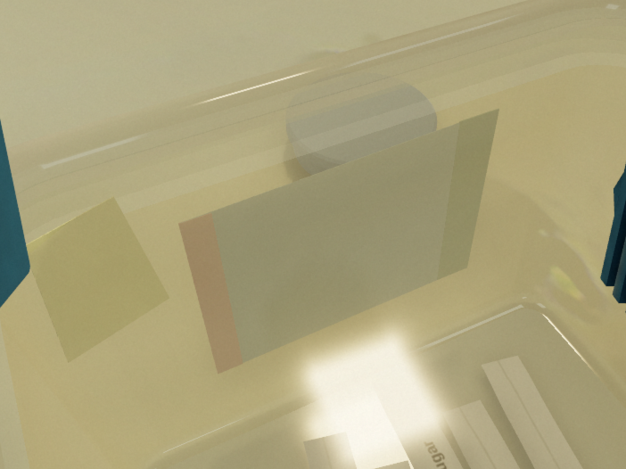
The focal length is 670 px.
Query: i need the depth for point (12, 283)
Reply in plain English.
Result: About 8.2 centimetres from the camera.
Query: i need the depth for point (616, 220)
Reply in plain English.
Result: It's roughly 8.1 centimetres from the lens.
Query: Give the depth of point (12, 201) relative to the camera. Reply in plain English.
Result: 8.2 centimetres from the camera.
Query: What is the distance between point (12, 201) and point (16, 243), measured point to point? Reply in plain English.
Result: About 0.5 centimetres, straight-line.
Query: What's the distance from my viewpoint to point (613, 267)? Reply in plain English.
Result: 8.2 centimetres.
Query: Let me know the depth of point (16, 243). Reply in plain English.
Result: Estimated at 8.3 centimetres.
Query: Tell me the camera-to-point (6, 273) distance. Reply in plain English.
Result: Close to 8.1 centimetres.
